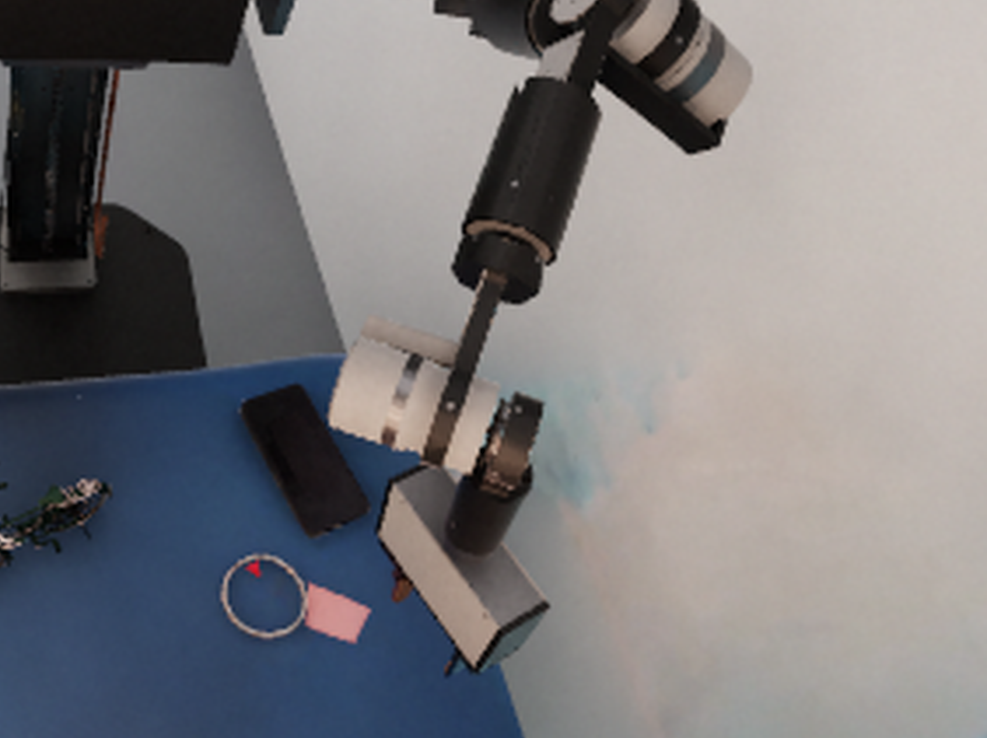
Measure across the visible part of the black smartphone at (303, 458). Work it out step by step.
Actual span ~ 16.4 cm
Endpoints: (267, 392), (339, 524)
Apparent span = sqrt((339 - 267)**2 + (524 - 392)**2) = 150 px
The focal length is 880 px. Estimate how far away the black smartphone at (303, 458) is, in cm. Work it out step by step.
Depth = focal length * actual span / apparent span = 880 * 16.4 / 150 = 96.2 cm
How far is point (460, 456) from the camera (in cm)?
49.4
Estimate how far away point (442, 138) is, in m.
1.51
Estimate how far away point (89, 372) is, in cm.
135.6
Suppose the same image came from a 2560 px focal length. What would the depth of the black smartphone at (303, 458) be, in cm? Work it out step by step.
Depth = focal length * actual span / apparent span = 2560 * 16.4 / 150 = 279.9 cm
